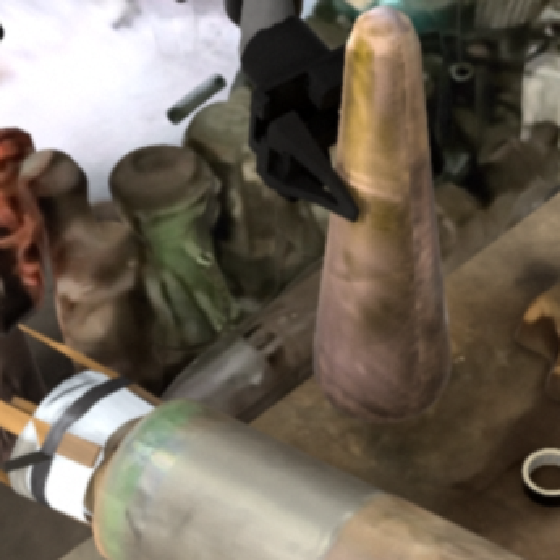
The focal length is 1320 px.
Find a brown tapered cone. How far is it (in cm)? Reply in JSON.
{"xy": [360, 371], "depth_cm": 95.7}
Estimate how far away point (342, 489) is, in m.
0.894
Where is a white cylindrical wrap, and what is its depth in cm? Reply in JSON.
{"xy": [44, 449], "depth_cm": 96.4}
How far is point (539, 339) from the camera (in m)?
1.131
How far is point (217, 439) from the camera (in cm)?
92.6
